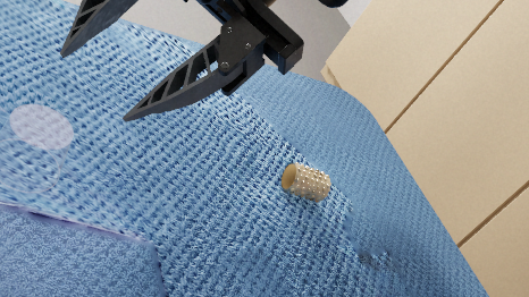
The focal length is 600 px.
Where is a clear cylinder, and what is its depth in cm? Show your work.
Pixel: (25, 168)
Endpoints: (11, 189), (51, 108)
Apparent span = √((51 − 11)² + (189 − 108)²) = 90 px
True span ≈ 5.1 cm
Depth = focal length × true span ÷ apparent span = 600 × 5.1 ÷ 90 = 34.0 cm
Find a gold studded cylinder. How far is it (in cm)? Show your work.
Pixel: (315, 183)
Endpoints: (282, 174), (330, 190)
Apparent span = √((330 − 282)² + (190 − 174)²) = 51 px
True span ≈ 3.9 cm
Depth = focal length × true span ÷ apparent span = 600 × 3.9 ÷ 51 = 45.9 cm
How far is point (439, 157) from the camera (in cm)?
202.4
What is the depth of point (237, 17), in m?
0.34
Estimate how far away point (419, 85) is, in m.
2.17
